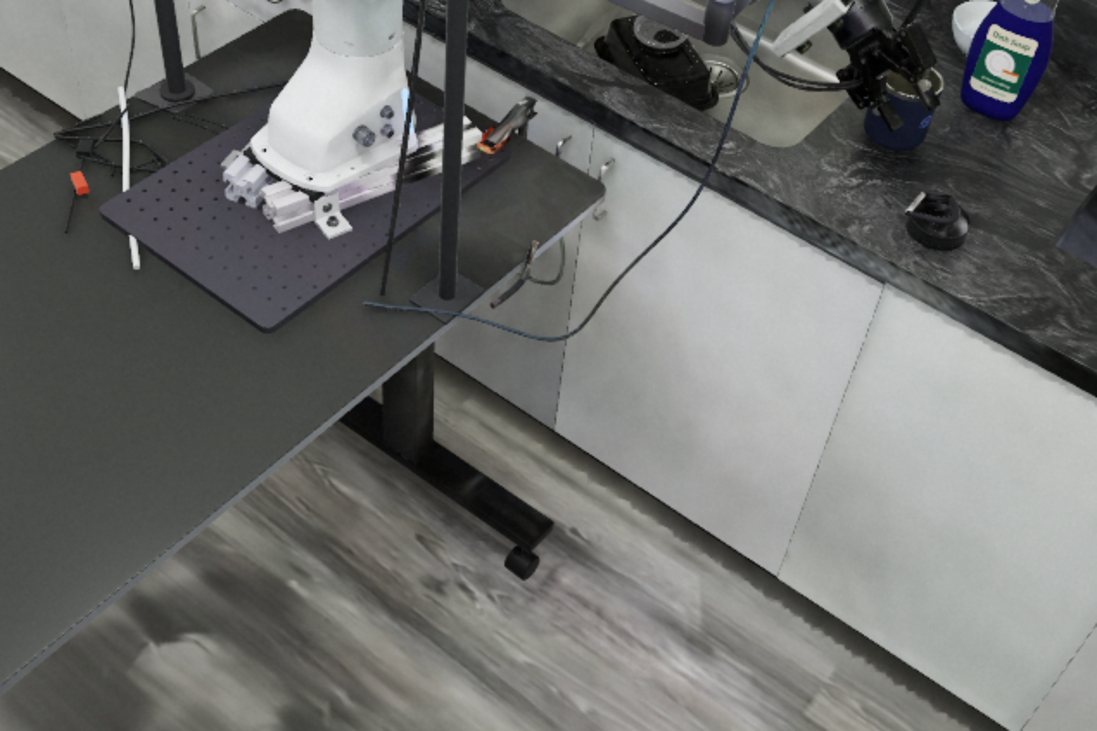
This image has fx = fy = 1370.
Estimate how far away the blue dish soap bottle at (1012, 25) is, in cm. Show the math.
Real span ≈ 9.9 cm
Opposite edges: (987, 13), (1052, 46)
Span in pixels = √((1052 − 987)² + (46 − 13)²) = 73 px
Distance from the camera = focal length × real span / span in pixels = 1370 × 9.9 / 73 = 185.8 cm
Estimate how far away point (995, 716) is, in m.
2.17
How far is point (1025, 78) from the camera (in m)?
1.93
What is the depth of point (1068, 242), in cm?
222.7
